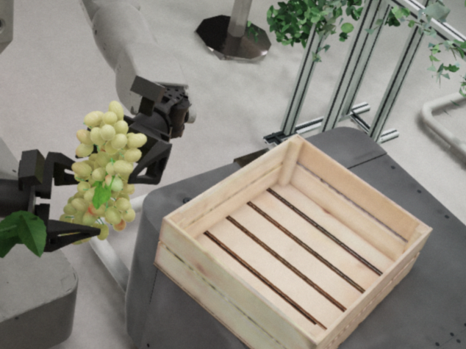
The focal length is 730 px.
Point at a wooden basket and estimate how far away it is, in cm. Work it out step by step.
Pixel: (239, 264)
Edges: (219, 182), (369, 313)
Size in pixels = sqrt((369 - 219)^2 + (313 - 182)^2) = 199 px
Real size ≈ 40.1 cm
Depth = focal length * real size / size in pixels = 730 * 40.1 / 199 = 147.1 cm
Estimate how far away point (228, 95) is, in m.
2.756
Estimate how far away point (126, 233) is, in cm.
212.8
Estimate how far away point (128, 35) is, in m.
1.298
